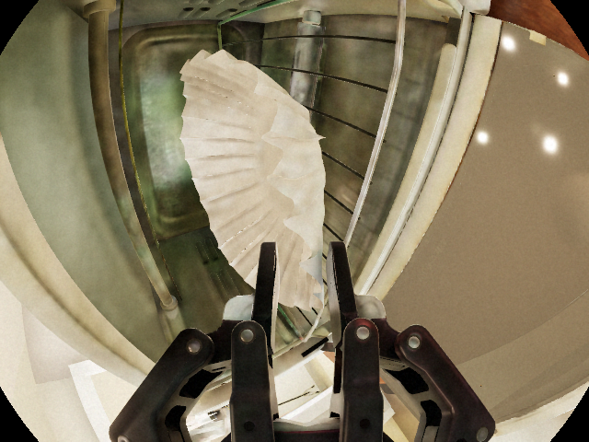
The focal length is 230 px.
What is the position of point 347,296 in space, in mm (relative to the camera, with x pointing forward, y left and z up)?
(82, -20, -28)

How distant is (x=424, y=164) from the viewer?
0.344 ft

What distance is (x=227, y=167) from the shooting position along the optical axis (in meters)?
0.19

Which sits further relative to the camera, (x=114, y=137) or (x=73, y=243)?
(x=114, y=137)

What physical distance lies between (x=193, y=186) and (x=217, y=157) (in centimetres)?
12.3

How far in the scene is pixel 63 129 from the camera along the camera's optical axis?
2.42 inches

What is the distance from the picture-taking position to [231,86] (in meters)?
0.13

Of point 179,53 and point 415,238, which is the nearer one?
point 415,238

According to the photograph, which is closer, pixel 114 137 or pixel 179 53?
pixel 114 137

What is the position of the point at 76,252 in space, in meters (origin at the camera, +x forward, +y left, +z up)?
(0.063, 0.086, -0.013)

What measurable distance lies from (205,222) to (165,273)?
0.318 ft

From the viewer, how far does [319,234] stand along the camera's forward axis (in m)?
0.10

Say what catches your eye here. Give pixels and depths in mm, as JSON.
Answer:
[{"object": "oven rack", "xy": [397, 63], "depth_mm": 65}]

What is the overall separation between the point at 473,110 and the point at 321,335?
0.724 ft

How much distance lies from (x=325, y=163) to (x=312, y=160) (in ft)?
0.30

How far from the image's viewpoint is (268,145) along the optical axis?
165 mm

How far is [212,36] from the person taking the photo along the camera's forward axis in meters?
0.18

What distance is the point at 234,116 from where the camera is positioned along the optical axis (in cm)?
15.8
